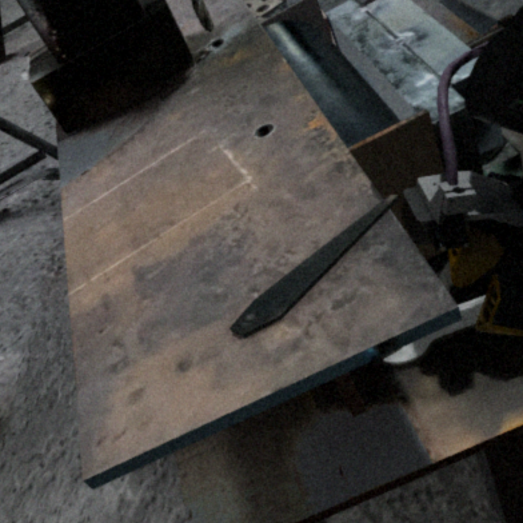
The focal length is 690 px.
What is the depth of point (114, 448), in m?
0.436
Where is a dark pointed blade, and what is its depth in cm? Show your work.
Position in the image: (247, 324)
Opposite edges: (237, 333), (376, 224)
Apparent size = √((376 − 237)² + (333 − 224)²) = 177 px
Real size ≈ 11.9 cm
Distance from the camera = focal length × real size / apparent size = 690 × 11.9 / 177 = 46.4 cm
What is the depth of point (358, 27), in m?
0.723
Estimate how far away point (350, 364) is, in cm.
40.9
